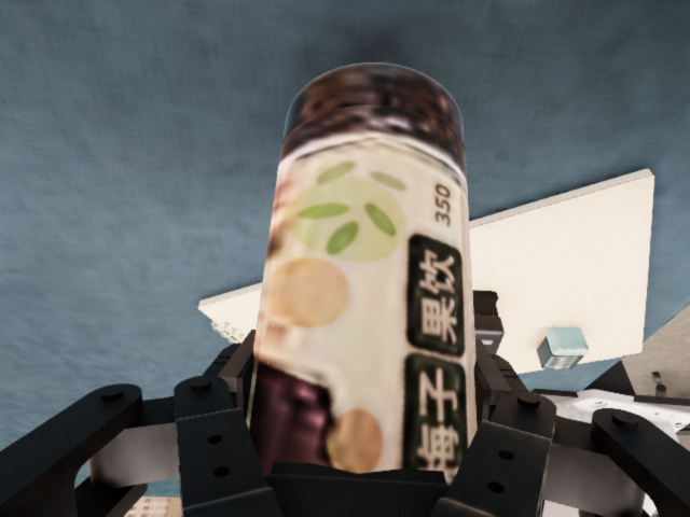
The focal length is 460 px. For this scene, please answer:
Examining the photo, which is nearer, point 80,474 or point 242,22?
point 242,22

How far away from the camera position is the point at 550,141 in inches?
9.03

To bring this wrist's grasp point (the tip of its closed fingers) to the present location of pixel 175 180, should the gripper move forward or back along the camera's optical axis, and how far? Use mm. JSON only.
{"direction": "forward", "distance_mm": 99}

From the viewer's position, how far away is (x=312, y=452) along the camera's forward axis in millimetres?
100

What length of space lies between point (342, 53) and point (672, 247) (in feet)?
0.805

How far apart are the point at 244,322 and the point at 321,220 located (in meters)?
0.244

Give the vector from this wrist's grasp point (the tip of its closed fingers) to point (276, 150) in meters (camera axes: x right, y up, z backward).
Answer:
(-0.041, 0.090, -0.084)

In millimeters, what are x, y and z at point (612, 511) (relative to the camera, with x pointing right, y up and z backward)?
(56, -52, -95)

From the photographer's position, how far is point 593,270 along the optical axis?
11.81 inches

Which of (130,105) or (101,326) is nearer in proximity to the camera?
(130,105)

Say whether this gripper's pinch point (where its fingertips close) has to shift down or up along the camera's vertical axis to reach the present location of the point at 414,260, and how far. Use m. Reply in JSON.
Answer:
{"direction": "up", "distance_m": 0.034}

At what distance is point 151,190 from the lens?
0.254 meters

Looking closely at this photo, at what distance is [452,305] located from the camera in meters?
0.120

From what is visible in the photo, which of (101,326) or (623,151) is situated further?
(101,326)

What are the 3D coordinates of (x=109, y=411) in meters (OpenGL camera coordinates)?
(-0.049, -0.032, -0.096)

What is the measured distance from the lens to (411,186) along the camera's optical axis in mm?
127

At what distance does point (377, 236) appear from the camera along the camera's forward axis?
0.390 feet

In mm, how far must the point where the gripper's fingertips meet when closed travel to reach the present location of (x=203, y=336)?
264

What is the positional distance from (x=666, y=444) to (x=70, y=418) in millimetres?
119

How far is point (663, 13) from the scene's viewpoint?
18.2 centimetres

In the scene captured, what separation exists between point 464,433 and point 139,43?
0.630ft

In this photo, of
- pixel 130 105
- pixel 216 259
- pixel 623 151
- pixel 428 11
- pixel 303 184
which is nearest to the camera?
pixel 303 184

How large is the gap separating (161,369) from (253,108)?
1.004 ft

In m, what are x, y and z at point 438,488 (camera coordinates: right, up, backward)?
(0.016, -0.039, -0.077)

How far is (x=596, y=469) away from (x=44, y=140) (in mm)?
263

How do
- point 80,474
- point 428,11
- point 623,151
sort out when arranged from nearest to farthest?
point 428,11 → point 623,151 → point 80,474

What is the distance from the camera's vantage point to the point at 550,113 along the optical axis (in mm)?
217
